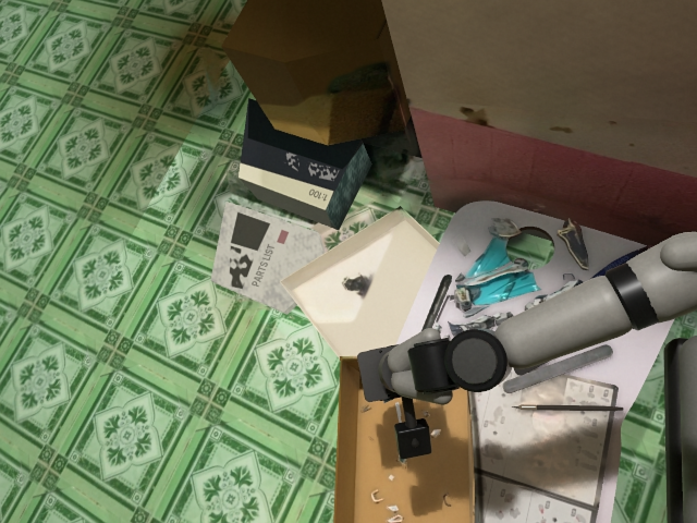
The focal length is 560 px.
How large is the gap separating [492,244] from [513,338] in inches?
18.68

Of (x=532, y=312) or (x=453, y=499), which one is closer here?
(x=532, y=312)

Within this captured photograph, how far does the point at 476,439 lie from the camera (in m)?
0.911

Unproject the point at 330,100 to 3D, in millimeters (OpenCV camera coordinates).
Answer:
(-38, -343, 1202)

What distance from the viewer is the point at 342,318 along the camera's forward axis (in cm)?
132.3

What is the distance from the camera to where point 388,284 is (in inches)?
52.09

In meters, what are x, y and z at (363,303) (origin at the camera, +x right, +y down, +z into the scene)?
(0.035, 0.099, 1.323)

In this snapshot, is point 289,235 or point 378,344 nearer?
point 378,344

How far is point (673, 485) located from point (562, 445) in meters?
0.299

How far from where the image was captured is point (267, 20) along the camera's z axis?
1.136 m

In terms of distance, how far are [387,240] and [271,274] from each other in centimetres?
31.0

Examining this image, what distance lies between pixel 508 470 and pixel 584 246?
396 millimetres

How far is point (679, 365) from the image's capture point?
1.058 metres

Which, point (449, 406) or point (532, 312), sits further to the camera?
point (449, 406)

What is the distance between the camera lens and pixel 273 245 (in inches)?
57.64

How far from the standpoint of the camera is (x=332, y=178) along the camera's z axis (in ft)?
4.335

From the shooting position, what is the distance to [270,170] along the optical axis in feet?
4.507
